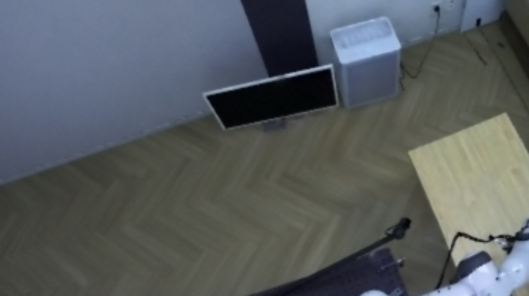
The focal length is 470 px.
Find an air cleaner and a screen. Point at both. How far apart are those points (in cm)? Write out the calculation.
Air cleaner: at (363, 68), depth ~ 252.1 cm
Screen: at (255, 97), depth ~ 259.3 cm
Offset across the image ~ 61.6 cm
Depth offset = 259.3 - 252.1 = 7.2 cm
Total distance = sqrt(offset across the image**2 + depth offset**2) = sqrt(61.6**2 + 7.2**2) = 62.0 cm
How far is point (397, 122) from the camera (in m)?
2.75
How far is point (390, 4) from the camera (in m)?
2.62
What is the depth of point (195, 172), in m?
2.94
